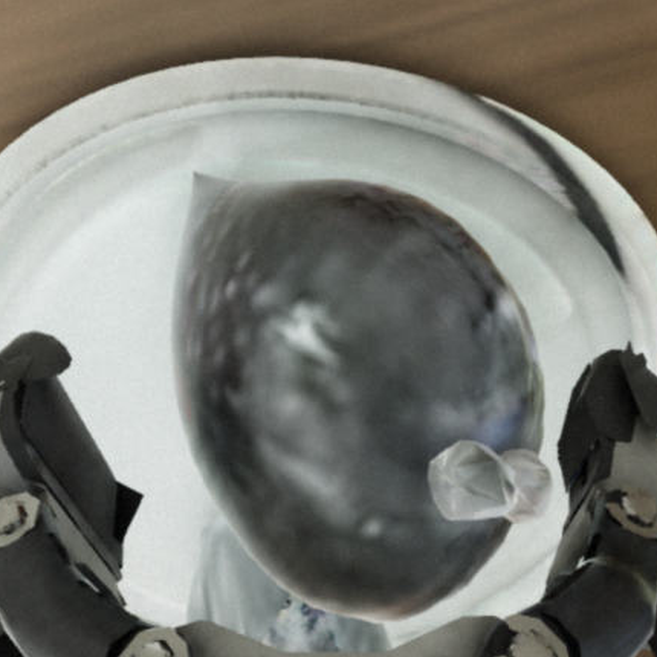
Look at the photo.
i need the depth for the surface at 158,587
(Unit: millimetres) About 241mm.
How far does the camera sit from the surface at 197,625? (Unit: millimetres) About 64mm.
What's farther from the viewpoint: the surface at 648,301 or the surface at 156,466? The surface at 156,466.
